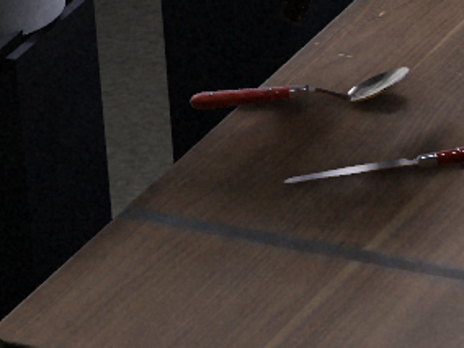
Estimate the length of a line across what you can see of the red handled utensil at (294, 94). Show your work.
Physical size ≈ 17.6 cm
Edges: (193, 107), (398, 82)
Size in the image = √((398 - 193)² + (107 - 82)²) = 207 px
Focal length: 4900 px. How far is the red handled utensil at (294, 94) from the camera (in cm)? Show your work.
Depth = focal length · physical size / size in the image = 4900 · 17.6 / 207 = 416.6 cm
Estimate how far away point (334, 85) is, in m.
4.197
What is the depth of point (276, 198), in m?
4.016
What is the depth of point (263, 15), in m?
4.771
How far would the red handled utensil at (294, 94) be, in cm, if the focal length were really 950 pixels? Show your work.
Depth = focal length · physical size / size in the image = 950 · 17.6 / 207 = 80.8 cm
